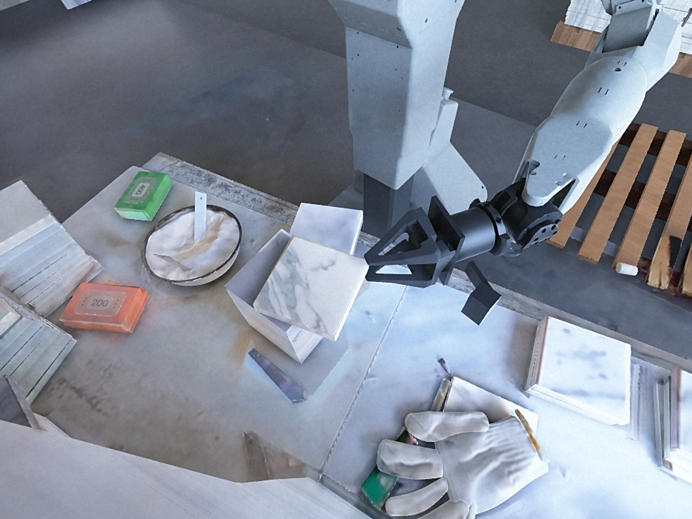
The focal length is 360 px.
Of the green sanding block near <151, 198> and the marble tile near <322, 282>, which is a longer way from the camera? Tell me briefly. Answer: The green sanding block is further away.
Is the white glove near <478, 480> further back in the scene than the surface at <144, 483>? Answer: Yes.
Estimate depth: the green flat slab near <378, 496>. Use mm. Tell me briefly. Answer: The depth is 395 millimeters.
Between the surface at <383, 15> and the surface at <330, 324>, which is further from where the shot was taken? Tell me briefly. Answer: The surface at <383, 15> is the farther one.
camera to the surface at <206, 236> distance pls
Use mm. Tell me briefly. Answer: 576 millimeters from the camera.
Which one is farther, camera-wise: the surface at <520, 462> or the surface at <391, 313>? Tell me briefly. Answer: The surface at <391, 313> is further away.
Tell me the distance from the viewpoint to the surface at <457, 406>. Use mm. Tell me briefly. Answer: 439 millimeters or so.
